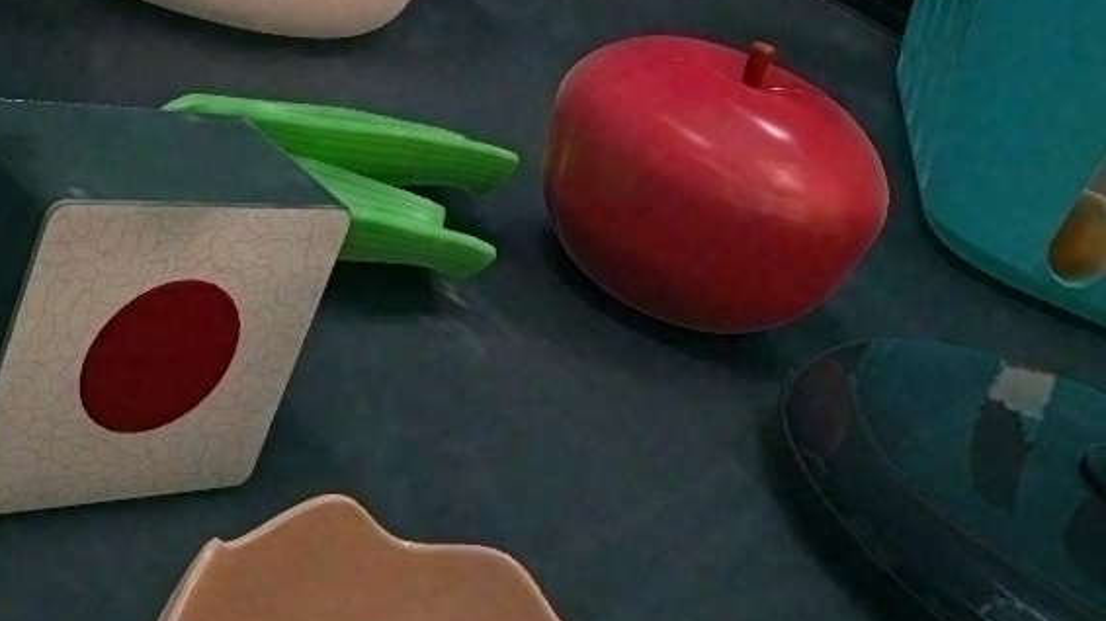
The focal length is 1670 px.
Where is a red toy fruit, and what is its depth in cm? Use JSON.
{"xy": [757, 221], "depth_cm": 25.0}
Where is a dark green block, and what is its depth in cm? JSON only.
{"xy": [106, 241], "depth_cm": 15.5}
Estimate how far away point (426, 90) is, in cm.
34.5
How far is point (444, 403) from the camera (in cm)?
22.1
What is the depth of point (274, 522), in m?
0.12
